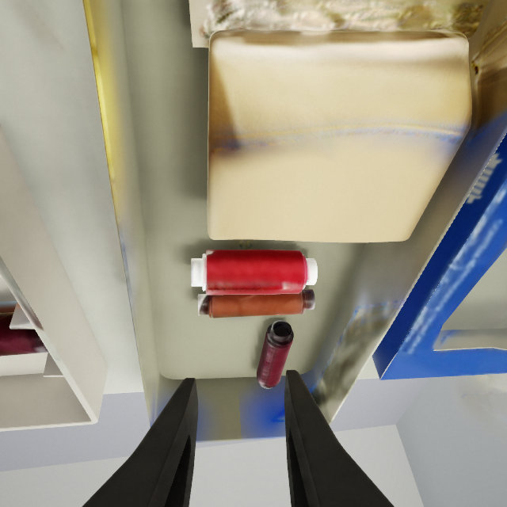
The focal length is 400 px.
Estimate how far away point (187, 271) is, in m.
0.199
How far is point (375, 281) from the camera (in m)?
0.185
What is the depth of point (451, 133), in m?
0.122
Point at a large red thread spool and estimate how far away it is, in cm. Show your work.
Position in the image: (261, 278)
Endpoints: (191, 272), (317, 272)
Span in the image = 317 - 191 = 126 px
Physical span ≈ 5.9 cm
Distance from the camera = focal length · physical span / span in the image = 400 · 5.9 / 126 = 18.7 cm
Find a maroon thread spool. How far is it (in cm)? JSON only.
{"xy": [275, 356], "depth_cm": 23.4}
